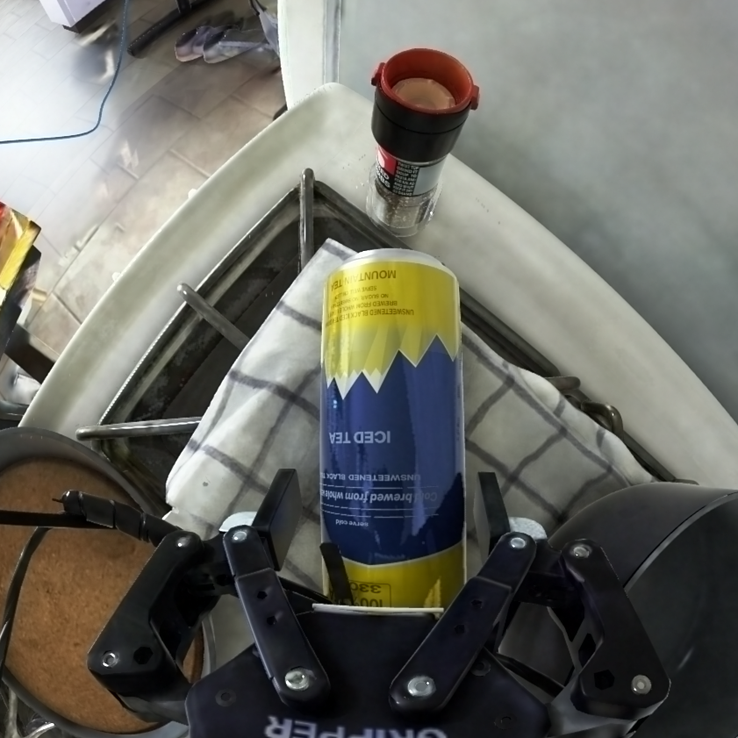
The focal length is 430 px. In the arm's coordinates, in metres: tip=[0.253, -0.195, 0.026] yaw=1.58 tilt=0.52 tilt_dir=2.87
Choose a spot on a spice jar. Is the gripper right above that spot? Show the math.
Spice jar: pixel (419, 116)
Spot straight below the gripper: (382, 475)
Offset right in the image ≈ 0.006 m
Offset up in the image ≈ 0.134 m
Image right, in the arm's axes = (cos(yaw), sin(yaw)) = (cos(1.58), sin(1.58)) = (-0.009, 1.000)
Image up, in the arm's axes = (-sin(yaw), cos(yaw)) = (-1.000, -0.009)
Move = offset right · image right + offset up · image up = 0.006 · (-0.009, 1.000) + 0.134 · (-1.000, -0.009) = (-0.134, 0.005) m
New position = tip + move = (0.253, -0.195) + (-0.134, 0.005) = (0.119, -0.190) m
Length of the move = √((-0.134)² + 0.005²) = 0.134 m
Lined up (within 0.02 m)? 0.134 ≥ 0.02, so no
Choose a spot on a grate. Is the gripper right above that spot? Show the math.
Grate: pixel (192, 301)
Spot straight below the gripper: (382, 475)
Offset right in the image ≈ -0.098 m
Offset up in the image ≈ 0.083 m
Image right, in the arm's axes = (cos(yaw), sin(yaw)) = (cos(1.58), sin(1.58)) = (-0.009, 1.000)
Image up, in the arm's axes = (-sin(yaw), cos(yaw)) = (-1.000, -0.009)
Move = offset right · image right + offset up · image up = -0.098 · (-0.009, 1.000) + 0.083 · (-1.000, -0.009) = (-0.082, -0.099) m
New position = tip + move = (0.253, -0.195) + (-0.082, -0.099) = (0.171, -0.294) m
Length of the move = √((-0.082)² + (-0.099)²) = 0.129 m
Lined up (within 0.02 m)? 0.129 ≥ 0.02, so no
